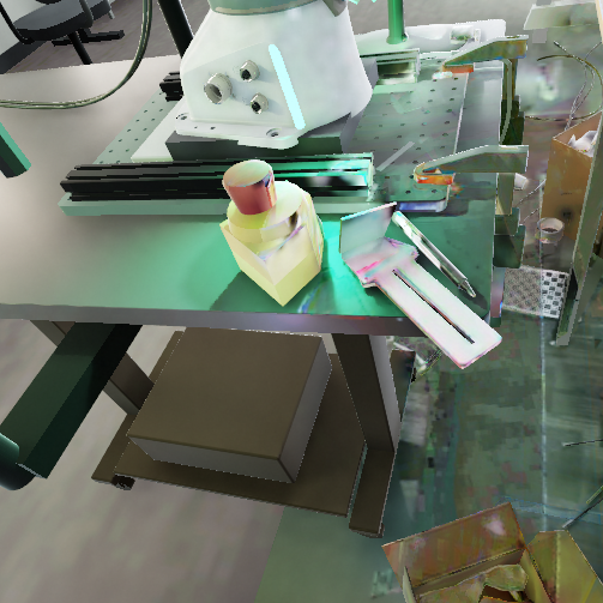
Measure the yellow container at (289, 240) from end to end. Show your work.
Real span ~ 11.0 cm
Edges: (222, 179), (317, 273)
Span in the image = sqrt((317 - 222)**2 + (273 - 179)**2) = 134 px
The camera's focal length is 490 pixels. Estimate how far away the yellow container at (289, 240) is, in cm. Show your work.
Depth = focal length * real span / span in the image = 490 * 11.0 / 134 = 40.2 cm
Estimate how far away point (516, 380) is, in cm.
138.7
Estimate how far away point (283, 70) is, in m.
0.451
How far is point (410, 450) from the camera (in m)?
1.314
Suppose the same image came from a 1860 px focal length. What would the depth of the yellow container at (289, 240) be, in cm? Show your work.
Depth = focal length * real span / span in the image = 1860 * 11.0 / 134 = 152.7 cm
